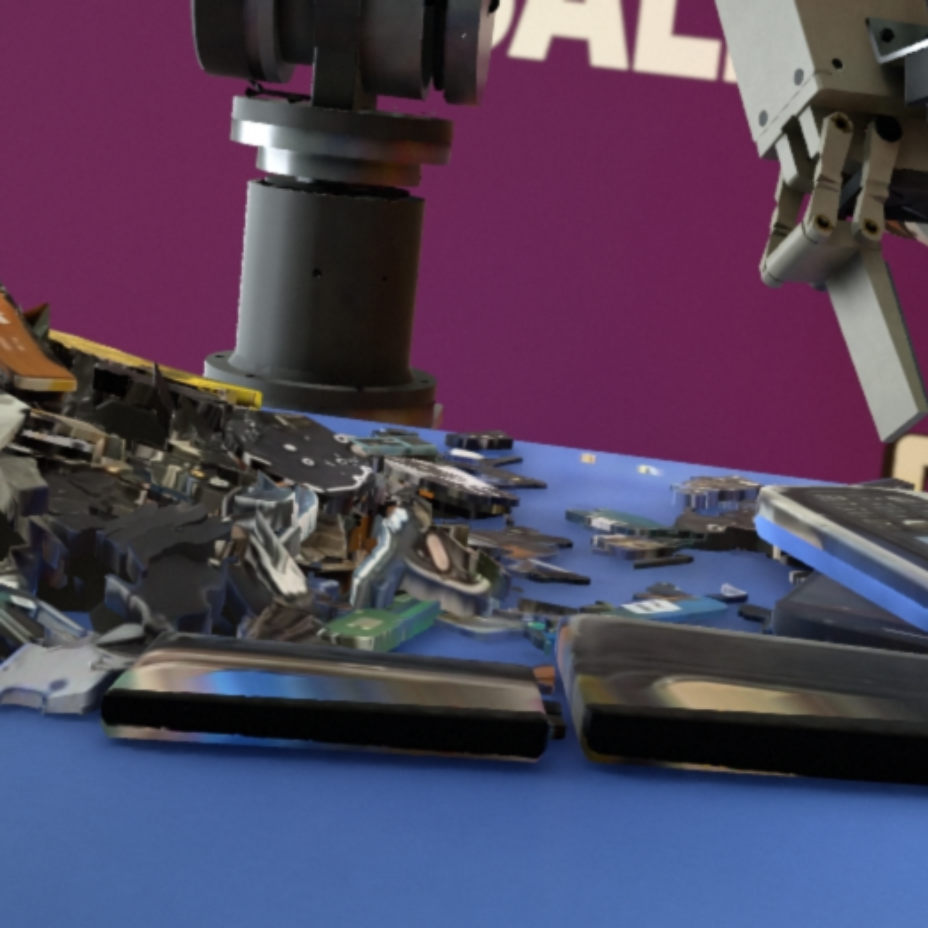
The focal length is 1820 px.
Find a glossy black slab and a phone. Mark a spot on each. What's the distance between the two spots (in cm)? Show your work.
Glossy black slab: pixel (226, 697), depth ≈ 34.7 cm
Phone: pixel (703, 703), depth ≈ 37.0 cm
Offset in the image plane ≈ 9.3 cm
Depth offset = 37.0 - 34.7 = 2.3 cm
Total distance = sqrt(offset in the image plane^2 + depth offset^2) = sqrt(9.3^2 + 2.3^2) = 9.6 cm
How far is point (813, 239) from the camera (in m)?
0.565
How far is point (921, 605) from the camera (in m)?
0.450
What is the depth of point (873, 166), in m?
0.586
